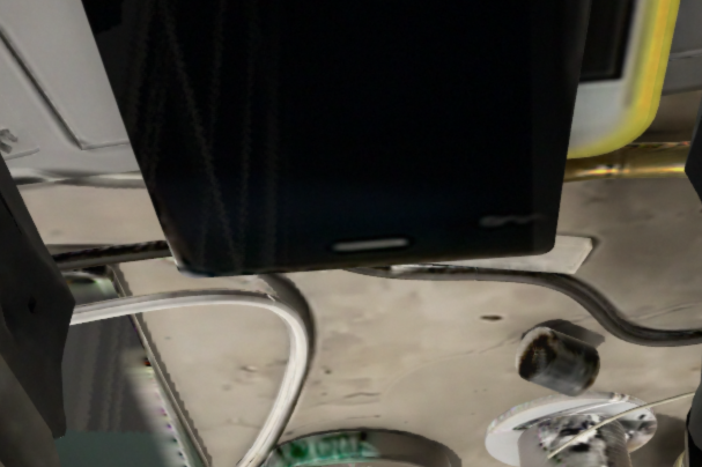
- the small black cap grip opening: 1.4 cm
- the small black cap longest dimension: 2.0 cm
- distance camera to the small black cap: 24.7 cm
